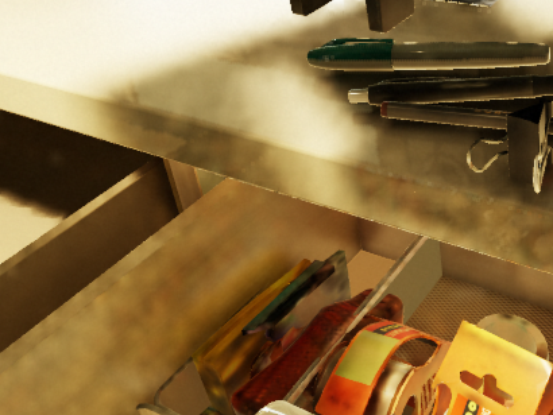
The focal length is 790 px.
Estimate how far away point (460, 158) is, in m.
0.371
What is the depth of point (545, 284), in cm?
54.5
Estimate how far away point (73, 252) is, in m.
0.485
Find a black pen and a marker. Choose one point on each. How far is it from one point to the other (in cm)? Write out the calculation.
Black pen: at (526, 88), depth ≈ 40.2 cm
Marker: at (530, 53), depth ≈ 42.4 cm
Offset across the image ≈ 2.0 cm
Depth offset = 42.4 - 40.2 = 2.2 cm
Straight-line distance = √(offset across the image² + depth offset²) = √(2.0² + 2.2²) = 3.0 cm
